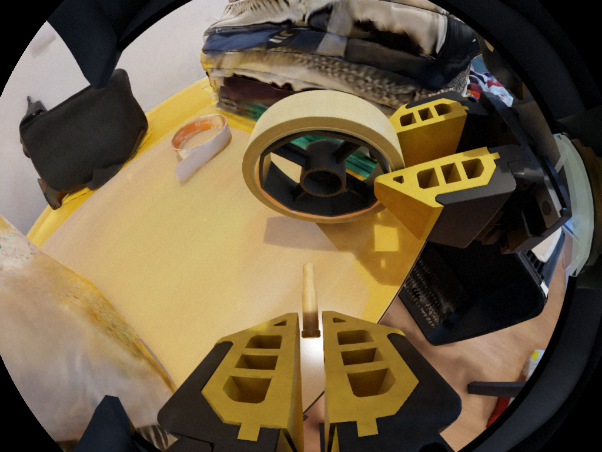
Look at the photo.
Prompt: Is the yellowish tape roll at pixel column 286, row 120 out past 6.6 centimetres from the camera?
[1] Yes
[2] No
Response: 1

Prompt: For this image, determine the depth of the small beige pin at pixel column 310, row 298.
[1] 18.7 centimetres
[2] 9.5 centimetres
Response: 2

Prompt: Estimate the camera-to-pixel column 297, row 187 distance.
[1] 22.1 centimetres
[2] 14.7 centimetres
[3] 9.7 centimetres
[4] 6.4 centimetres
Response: 2

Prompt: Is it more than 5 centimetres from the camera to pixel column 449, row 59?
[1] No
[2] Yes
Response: 2

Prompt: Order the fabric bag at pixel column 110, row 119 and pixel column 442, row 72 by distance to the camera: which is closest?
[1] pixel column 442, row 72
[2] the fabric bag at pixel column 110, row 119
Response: 1

